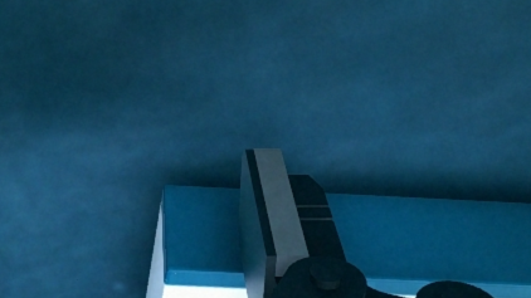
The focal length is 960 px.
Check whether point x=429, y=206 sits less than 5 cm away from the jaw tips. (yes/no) no
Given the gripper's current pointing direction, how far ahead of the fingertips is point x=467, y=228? 0.9 cm
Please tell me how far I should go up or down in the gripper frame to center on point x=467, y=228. down by 1.4 cm
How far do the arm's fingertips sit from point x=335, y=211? 5.4 cm
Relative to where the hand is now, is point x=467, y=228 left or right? right
